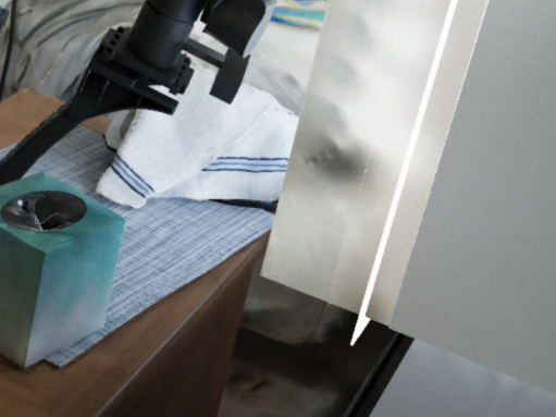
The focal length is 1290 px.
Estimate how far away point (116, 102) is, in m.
1.361
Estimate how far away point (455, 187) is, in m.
1.148
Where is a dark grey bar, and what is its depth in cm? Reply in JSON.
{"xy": [13, 168], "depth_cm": 140.8}
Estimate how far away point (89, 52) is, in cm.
206.1
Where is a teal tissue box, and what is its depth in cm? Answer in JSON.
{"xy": [15, 299], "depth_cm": 118.8}
